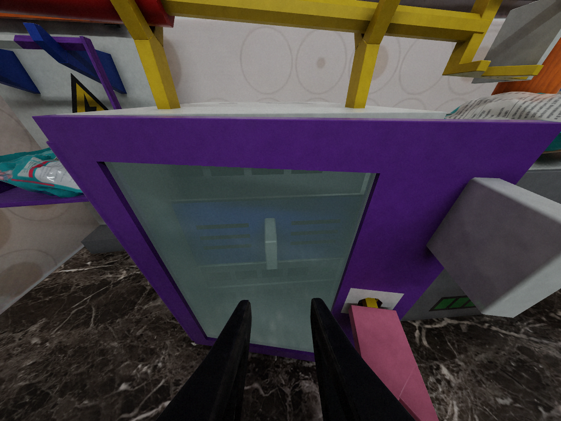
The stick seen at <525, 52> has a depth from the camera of 11.9 centimeters.
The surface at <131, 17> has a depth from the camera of 8.3 centimeters.
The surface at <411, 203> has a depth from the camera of 7.0 centimeters.
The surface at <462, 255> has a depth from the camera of 6.4 centimeters.
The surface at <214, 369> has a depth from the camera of 5.2 centimeters.
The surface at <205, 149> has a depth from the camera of 6.8 centimeters.
